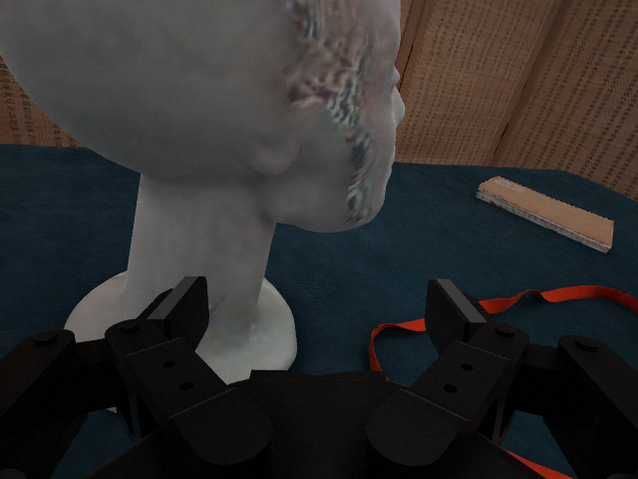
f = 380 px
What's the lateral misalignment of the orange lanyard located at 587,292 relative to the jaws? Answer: Right: 31.2 cm
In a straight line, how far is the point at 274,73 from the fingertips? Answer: 8.6 cm
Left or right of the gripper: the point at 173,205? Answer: Left
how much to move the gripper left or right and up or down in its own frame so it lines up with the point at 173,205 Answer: Left: 7.1 cm, up: 2.8 cm
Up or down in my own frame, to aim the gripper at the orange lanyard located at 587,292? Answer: Down
